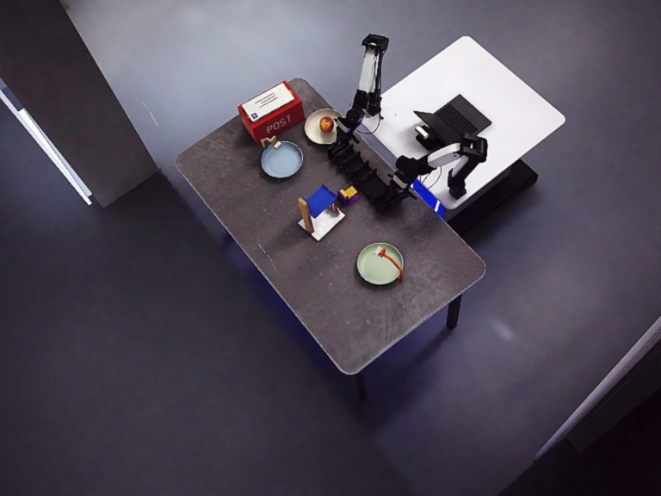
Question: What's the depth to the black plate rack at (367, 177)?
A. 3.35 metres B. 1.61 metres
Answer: A

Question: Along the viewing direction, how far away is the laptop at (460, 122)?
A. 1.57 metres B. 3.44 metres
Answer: B

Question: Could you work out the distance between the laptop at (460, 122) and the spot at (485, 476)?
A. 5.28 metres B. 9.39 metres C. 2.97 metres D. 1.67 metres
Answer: D

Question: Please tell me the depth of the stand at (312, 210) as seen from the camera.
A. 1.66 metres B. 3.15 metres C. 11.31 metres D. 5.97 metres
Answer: B

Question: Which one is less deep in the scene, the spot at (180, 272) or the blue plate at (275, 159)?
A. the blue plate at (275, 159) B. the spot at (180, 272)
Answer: A

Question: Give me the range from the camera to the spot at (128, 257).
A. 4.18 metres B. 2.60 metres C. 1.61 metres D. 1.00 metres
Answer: A

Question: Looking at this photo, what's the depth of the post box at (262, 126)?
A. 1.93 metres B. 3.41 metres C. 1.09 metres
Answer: B

